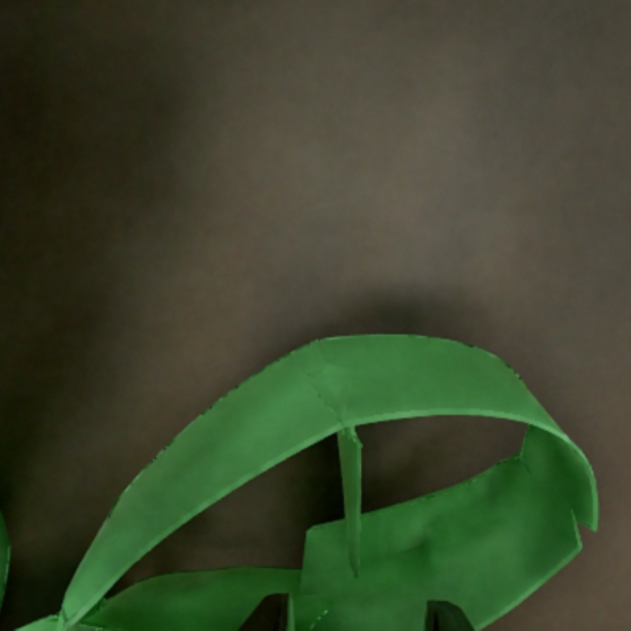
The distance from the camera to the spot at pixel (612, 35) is 0.103m.
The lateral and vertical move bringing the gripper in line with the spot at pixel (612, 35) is 0.034m right and 0.072m up.
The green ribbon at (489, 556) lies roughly 0.023m from the fingertips.
